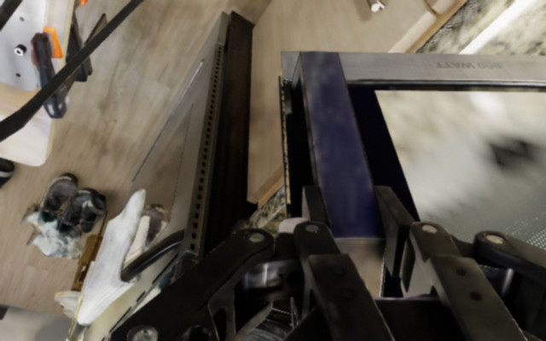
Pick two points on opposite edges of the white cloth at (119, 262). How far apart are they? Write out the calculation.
True span ≈ 23.7 cm
Edges: (102, 312), (145, 191)
Span in the image = √((145 − 102)² + (312 − 191)²) = 128 px
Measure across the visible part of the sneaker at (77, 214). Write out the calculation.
True span ≈ 15.0 cm
Edges: (66, 207), (94, 226)
Span in the image = √((94 − 66)² + (226 − 207)²) = 34 px
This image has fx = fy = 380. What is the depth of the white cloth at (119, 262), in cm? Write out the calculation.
Distance = focal length × true span / span in the image = 380 × 23.7 / 128 = 70.4 cm
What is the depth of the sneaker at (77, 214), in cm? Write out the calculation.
Distance = focal length × true span / span in the image = 380 × 15.0 / 34 = 167.6 cm
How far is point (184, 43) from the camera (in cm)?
125.4
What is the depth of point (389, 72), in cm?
29.3
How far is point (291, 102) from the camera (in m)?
0.269
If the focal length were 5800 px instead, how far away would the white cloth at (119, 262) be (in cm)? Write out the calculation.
Distance = focal length × true span / span in the image = 5800 × 23.7 / 128 = 1073.9 cm
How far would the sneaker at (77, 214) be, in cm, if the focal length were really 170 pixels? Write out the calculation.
Distance = focal length × true span / span in the image = 170 × 15.0 / 34 = 75.0 cm
